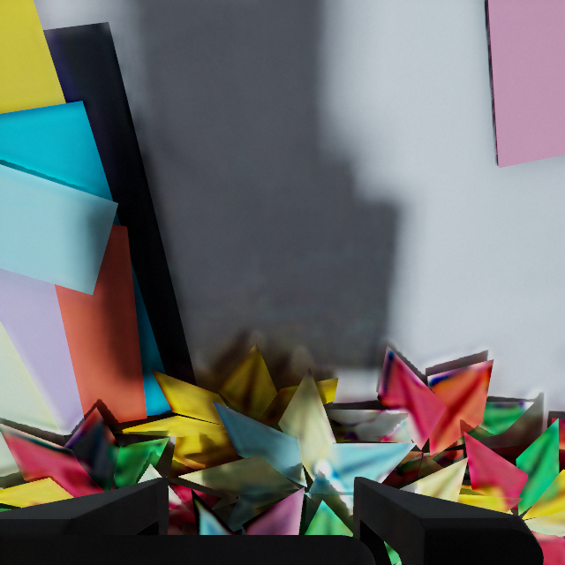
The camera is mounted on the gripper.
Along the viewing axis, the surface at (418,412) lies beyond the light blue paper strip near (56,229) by four centimetres.
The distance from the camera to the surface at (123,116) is twenty centimetres.
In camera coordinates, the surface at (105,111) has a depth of twenty centimetres.
